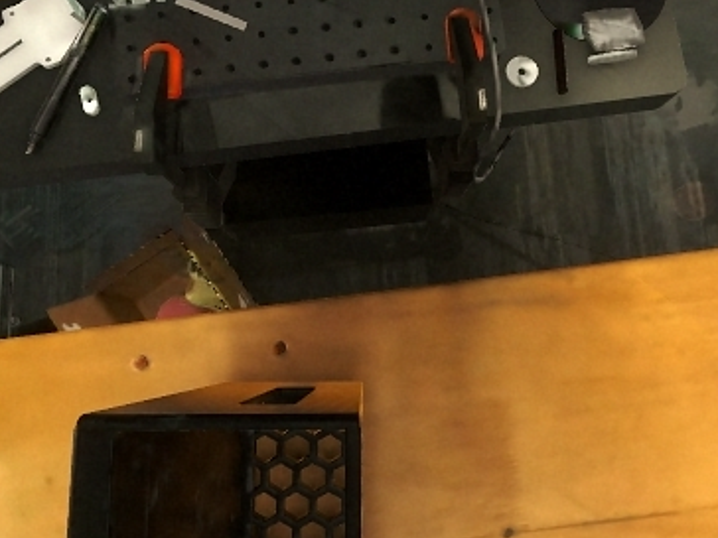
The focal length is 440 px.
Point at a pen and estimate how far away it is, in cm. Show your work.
Position in the image: (40, 133)
Endpoints: (27, 153), (103, 6)
Apparent size = √((103 - 27)² + (153 - 6)²) = 165 px
Real size ≈ 13.0 cm
Distance = focal length · real size / apparent size = 440 · 13.0 / 165 = 34.7 cm
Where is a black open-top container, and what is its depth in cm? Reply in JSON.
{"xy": [166, 523], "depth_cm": 15.1}
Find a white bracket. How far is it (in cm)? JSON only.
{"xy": [36, 26], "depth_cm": 34.6}
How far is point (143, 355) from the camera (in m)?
0.25
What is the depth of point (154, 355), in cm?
25.4
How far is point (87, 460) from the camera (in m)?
0.12
